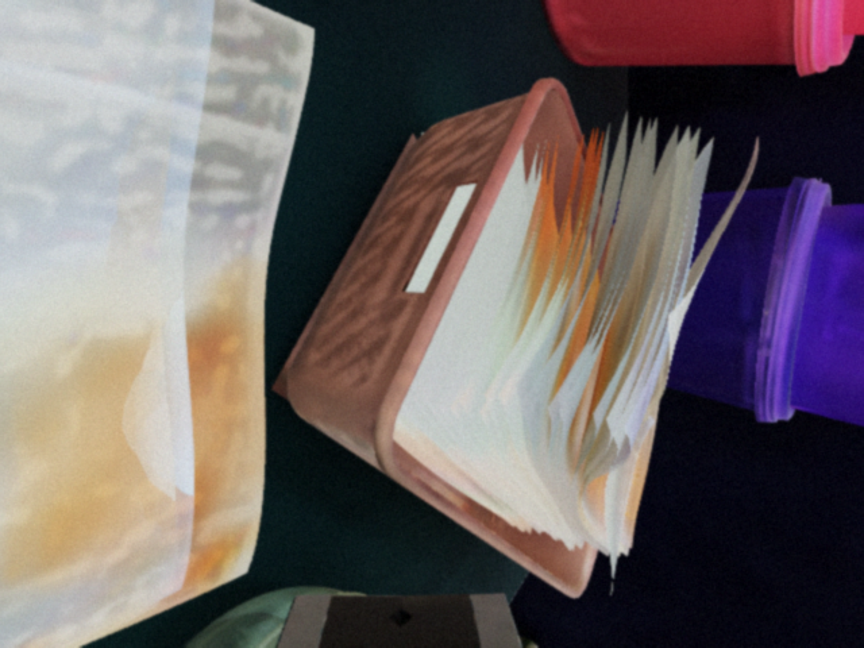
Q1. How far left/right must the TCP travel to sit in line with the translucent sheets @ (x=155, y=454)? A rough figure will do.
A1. Left by 3 in.

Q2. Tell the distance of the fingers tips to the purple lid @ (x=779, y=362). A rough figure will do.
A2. 18 in.

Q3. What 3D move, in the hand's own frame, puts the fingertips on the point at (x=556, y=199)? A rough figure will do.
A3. Right by 4 in, then up by 4 in, then forward by 11 in.

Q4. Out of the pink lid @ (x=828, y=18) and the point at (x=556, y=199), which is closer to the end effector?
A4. The point at (x=556, y=199).

